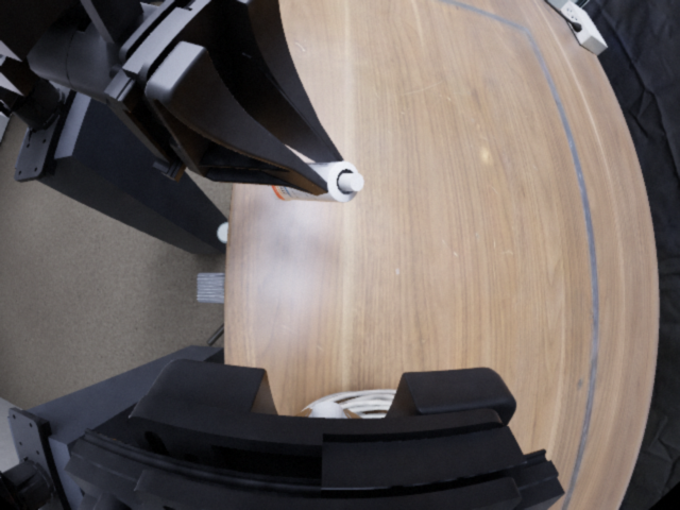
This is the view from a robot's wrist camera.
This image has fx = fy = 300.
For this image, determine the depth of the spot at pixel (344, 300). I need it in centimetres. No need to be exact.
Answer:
27 cm
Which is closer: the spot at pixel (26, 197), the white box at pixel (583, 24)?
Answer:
the white box at pixel (583, 24)
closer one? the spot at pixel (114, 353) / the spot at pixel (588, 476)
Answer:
the spot at pixel (588, 476)
